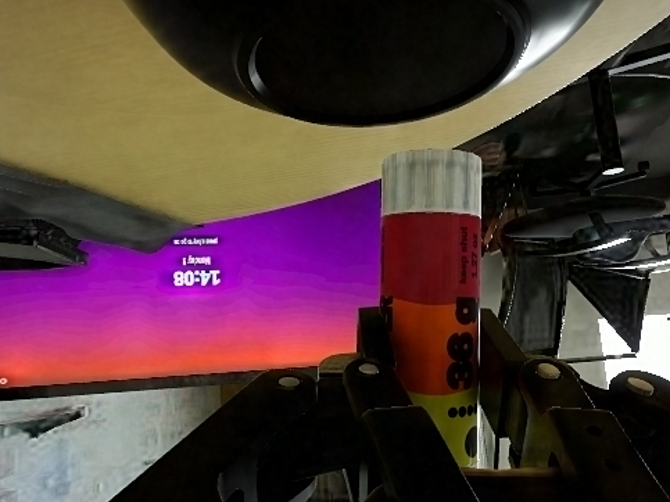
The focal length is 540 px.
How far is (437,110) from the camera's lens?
0.709 feet

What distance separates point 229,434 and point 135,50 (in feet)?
0.77

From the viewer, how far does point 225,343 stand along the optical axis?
72.2cm

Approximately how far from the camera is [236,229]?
29.55 inches

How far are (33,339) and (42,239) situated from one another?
0.713 ft

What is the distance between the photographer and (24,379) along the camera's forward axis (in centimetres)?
66.5

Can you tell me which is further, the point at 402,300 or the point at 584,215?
the point at 584,215

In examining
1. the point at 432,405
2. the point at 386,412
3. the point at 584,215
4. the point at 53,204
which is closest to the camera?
the point at 386,412

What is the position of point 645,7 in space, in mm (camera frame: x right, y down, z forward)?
(149, -117, 259)

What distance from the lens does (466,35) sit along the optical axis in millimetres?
169

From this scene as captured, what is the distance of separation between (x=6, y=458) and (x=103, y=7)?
1890 mm

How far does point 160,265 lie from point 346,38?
1.996 feet

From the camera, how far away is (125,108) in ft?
1.10

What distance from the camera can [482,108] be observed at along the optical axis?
0.36 metres

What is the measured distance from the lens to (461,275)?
0.479 feet

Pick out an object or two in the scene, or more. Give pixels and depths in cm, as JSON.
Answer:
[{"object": "office chair", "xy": [609, 237], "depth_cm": 172.9}, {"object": "dark grey cloth", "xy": [151, 232], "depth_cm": 61.0}]

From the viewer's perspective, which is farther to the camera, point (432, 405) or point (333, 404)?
point (432, 405)

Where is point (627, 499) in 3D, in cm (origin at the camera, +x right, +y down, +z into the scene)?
(4.3, 3.6, 7.8)
